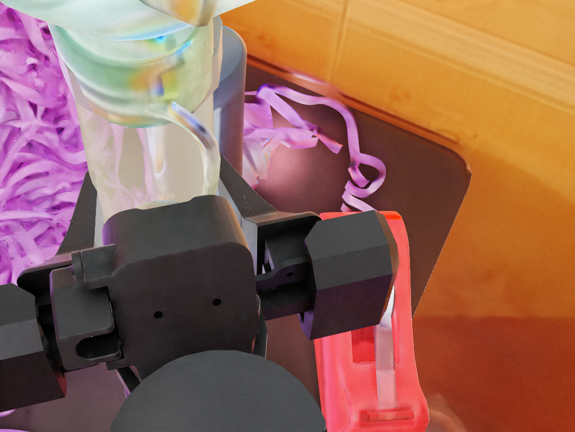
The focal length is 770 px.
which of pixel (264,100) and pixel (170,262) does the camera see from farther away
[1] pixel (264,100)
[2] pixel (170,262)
[1] pixel (264,100)
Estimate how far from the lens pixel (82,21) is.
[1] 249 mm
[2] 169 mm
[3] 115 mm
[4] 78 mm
[1] 249 mm
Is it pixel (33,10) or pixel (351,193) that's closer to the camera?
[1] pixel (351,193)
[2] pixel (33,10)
[2] pixel (33,10)
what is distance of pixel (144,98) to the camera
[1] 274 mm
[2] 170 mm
[1] 274 mm
